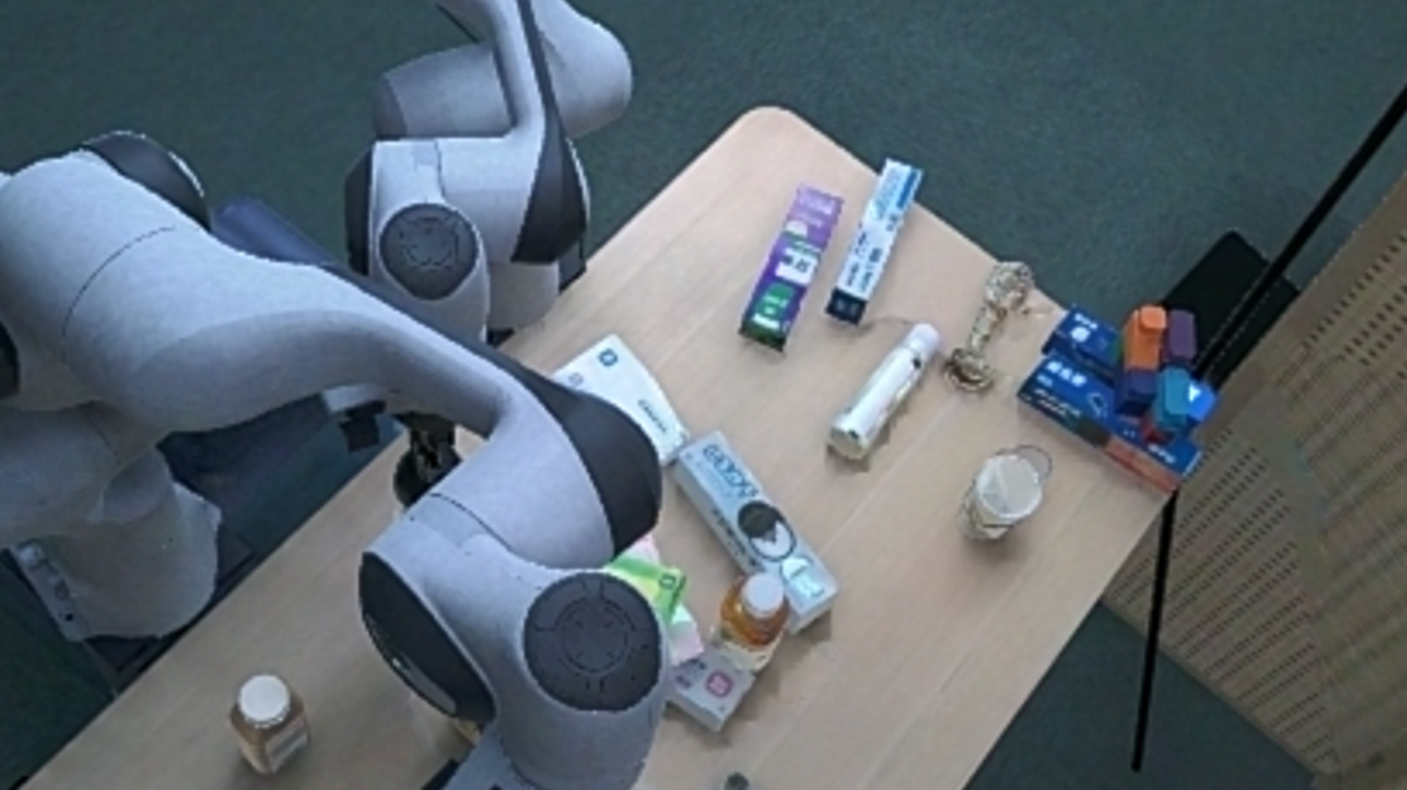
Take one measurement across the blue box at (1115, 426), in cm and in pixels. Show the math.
Actual size ≈ 20.6 cm
Endpoints: (1034, 372), (1186, 473)
Size in the image = √((1186 - 1034)² + (473 - 372)²) = 182 px
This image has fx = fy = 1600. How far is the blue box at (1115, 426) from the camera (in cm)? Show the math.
Depth = focal length × actual size / size in the image = 1600 × 20.6 / 182 = 181.1 cm
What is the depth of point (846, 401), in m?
1.853
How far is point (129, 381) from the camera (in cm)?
87.6
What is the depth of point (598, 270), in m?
1.881
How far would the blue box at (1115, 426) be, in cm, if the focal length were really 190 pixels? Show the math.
Depth = focal length × actual size / size in the image = 190 × 20.6 / 182 = 21.5 cm
